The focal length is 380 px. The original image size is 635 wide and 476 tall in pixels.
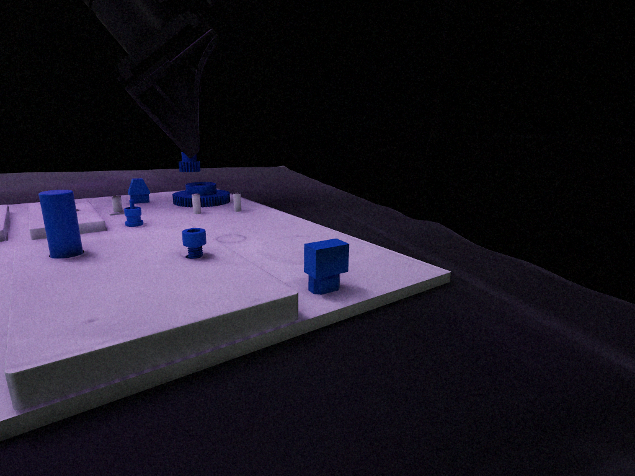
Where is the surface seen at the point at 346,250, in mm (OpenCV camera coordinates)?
(16, 6, 204)

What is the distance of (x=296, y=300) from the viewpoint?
17.4 centimetres

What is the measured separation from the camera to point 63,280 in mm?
183

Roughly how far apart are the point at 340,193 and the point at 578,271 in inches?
17.56

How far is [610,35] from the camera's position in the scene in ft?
1.953

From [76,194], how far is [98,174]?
0.207 meters

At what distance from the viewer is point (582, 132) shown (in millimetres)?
629

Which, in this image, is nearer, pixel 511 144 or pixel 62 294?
pixel 62 294

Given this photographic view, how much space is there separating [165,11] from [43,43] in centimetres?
119.2

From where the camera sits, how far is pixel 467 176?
82.1 centimetres

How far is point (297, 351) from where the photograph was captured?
165 millimetres

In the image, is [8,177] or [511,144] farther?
[511,144]

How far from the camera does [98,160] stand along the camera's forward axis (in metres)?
1.291

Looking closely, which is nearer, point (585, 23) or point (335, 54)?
point (585, 23)

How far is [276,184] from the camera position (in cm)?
62.2

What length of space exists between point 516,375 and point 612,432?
34 mm

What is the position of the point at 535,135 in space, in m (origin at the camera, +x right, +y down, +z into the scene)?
(0.392, -0.185, 0.692)
